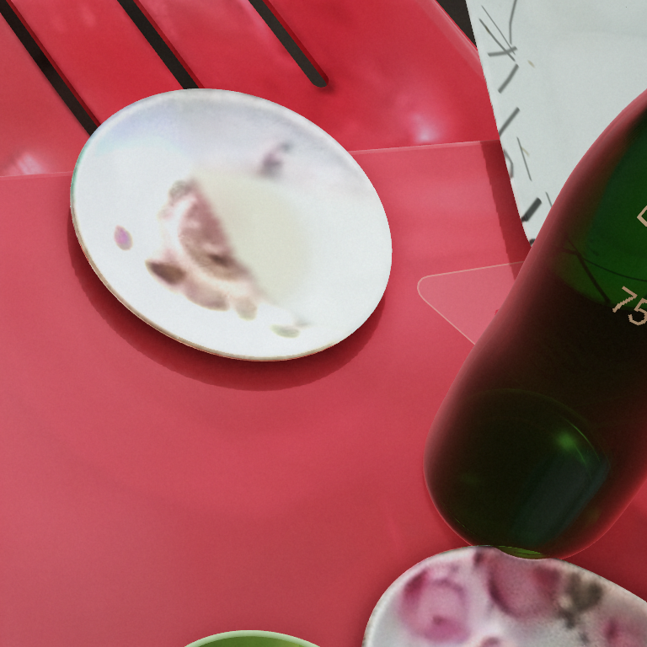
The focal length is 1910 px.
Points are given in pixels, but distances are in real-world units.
> dist pixel (503, 576) to pixel (3, 143)?
about 21.7 inches
> dist the small white saucer @ (200, 261) to pixel (116, 61)?
about 19.9 inches
> dist pixel (277, 355) to pixel (476, 558)?
about 4.1 inches
> dist pixel (519, 189) to pixel (417, 78)?
about 19.8 inches
